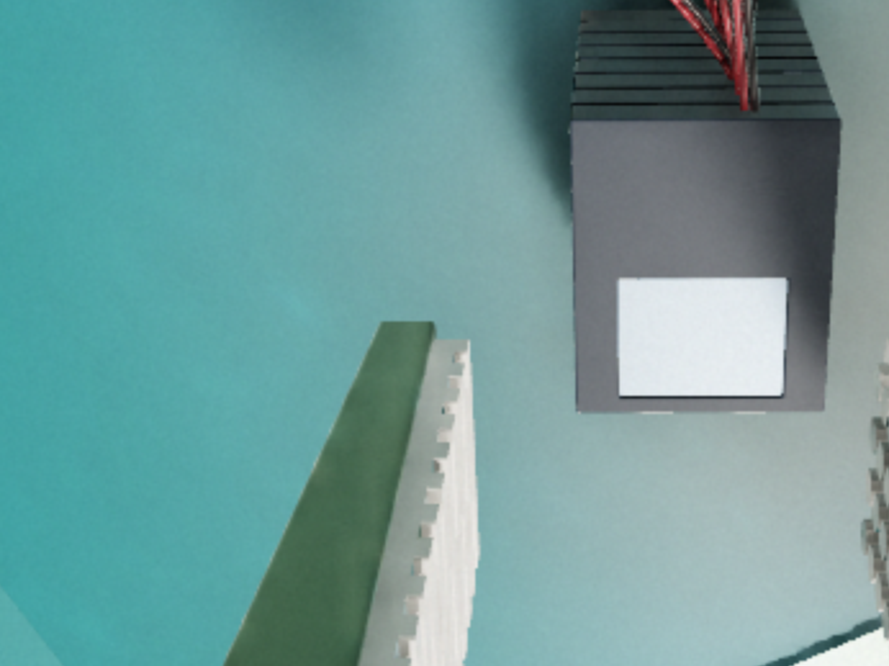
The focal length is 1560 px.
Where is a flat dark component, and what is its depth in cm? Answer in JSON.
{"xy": [674, 212], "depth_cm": 14.5}
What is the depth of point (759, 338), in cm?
15.1
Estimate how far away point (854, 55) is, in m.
0.178
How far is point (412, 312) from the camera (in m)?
0.193
